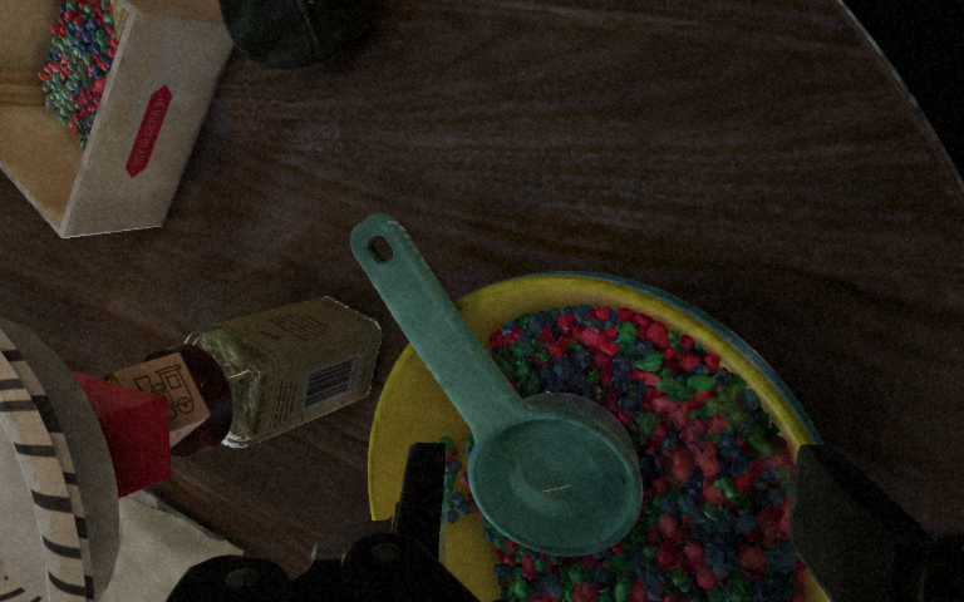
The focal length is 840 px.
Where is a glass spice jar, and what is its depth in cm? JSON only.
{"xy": [314, 375], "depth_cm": 37.2}
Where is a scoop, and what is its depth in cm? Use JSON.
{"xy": [530, 450], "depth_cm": 32.9}
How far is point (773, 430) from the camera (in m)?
0.272
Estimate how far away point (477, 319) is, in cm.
30.1
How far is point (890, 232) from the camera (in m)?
0.282
